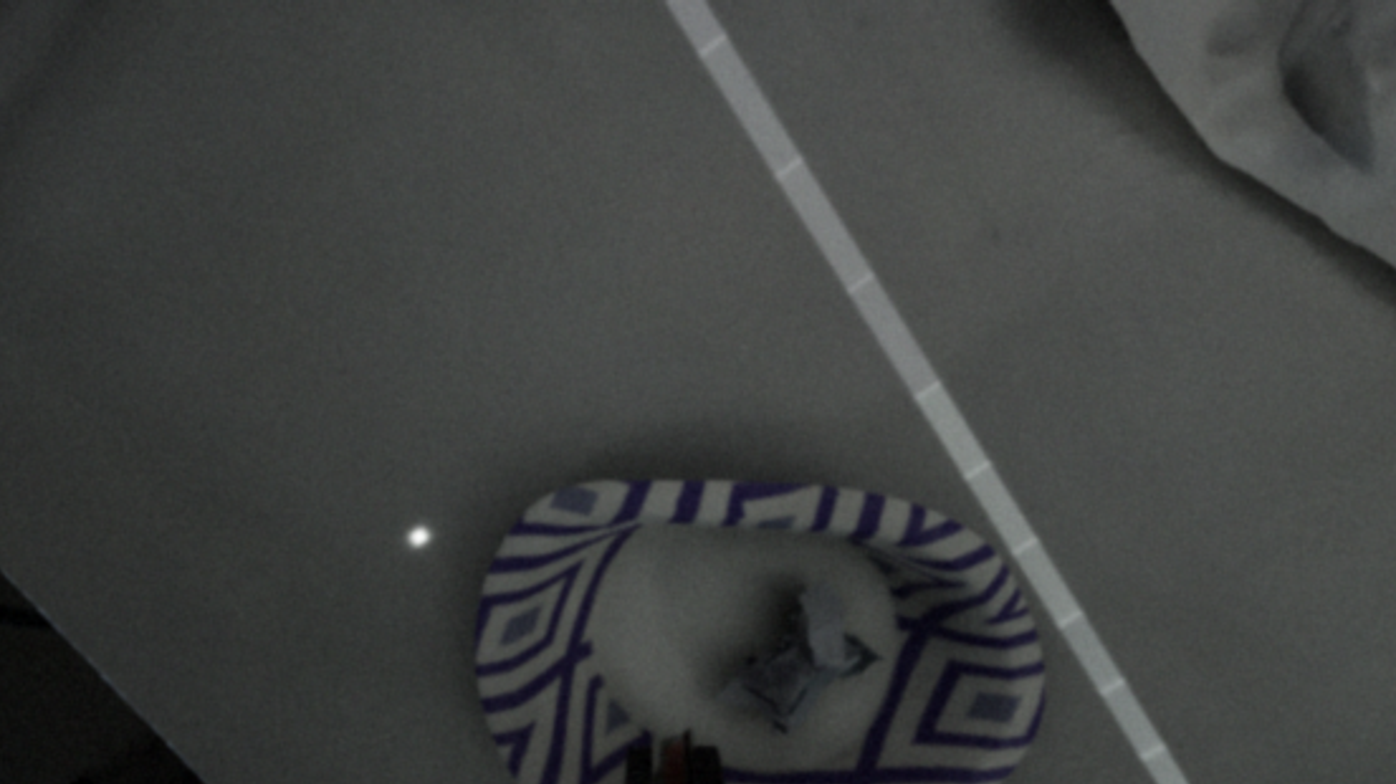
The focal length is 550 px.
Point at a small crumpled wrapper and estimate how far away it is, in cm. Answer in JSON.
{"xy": [800, 671], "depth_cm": 17.1}
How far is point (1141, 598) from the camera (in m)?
0.189
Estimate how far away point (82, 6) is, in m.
0.158
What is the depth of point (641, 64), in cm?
16.1
